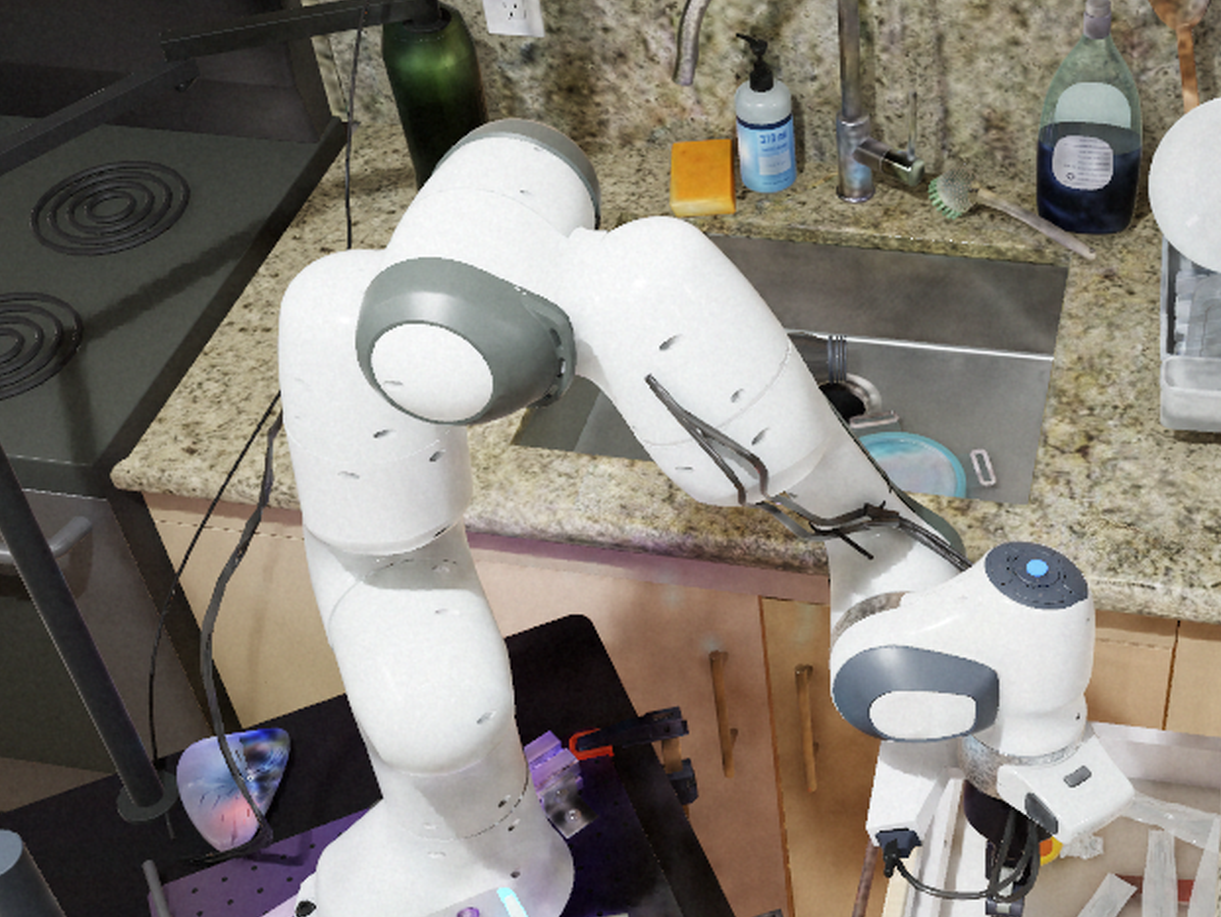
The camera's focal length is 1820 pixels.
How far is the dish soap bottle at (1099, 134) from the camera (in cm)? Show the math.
Actual size ~ 11.1 cm
Edge pixels: (1038, 134), (1142, 134)
Apparent size = 1142 - 1038 = 104 px
Distance = focal length * actual size / apparent size = 1820 * 11.1 / 104 = 194.2 cm
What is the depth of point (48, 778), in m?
2.219
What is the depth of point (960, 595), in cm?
119.9
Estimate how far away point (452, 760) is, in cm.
120.7
